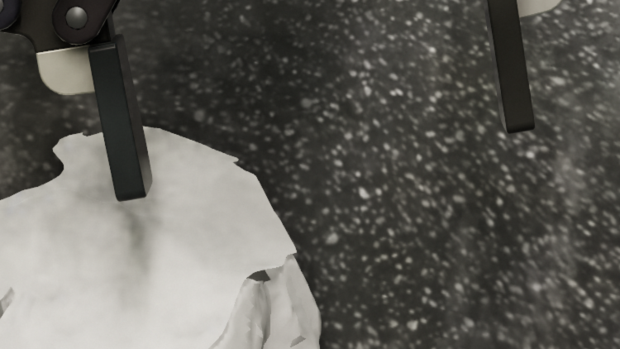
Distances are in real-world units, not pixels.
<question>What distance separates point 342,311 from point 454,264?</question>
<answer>I get 1.5 inches.</answer>
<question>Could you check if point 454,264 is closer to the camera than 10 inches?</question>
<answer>no</answer>
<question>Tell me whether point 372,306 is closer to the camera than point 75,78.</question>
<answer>no</answer>
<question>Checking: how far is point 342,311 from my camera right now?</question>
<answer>Looks like 23.8 inches.</answer>
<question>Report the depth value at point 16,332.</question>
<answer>Estimated at 21.1 inches.</answer>
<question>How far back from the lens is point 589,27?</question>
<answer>It's roughly 27.0 inches from the lens.</answer>
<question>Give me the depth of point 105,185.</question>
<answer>That's 22.9 inches.</answer>
